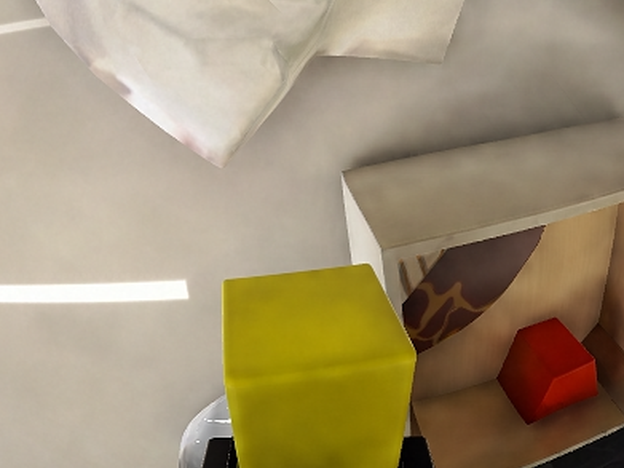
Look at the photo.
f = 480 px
**Question:** Say whether the red block at x=545, y=382 is less than 6cm from the pincer tips. Answer yes or no.
**Answer:** No

